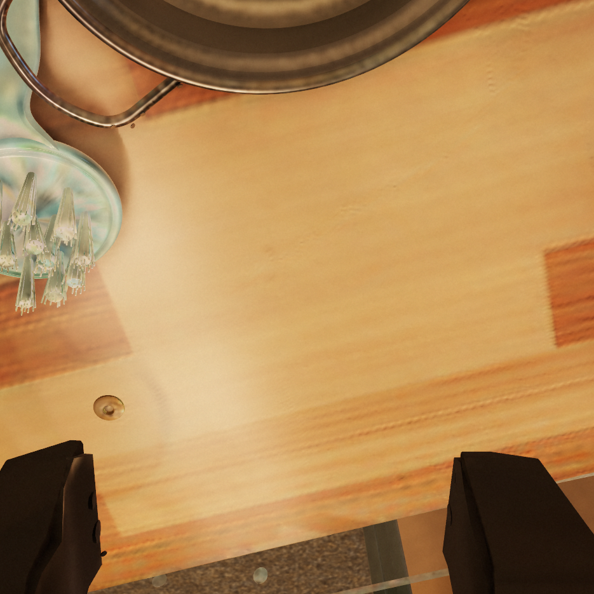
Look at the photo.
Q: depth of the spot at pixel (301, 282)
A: 24.1 centimeters
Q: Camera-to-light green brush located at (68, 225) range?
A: 20.0 centimeters
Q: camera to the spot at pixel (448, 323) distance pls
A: 25.0 centimeters
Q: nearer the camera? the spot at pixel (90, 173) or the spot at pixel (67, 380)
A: the spot at pixel (90, 173)
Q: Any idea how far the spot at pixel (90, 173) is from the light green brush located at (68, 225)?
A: 1.5 centimeters
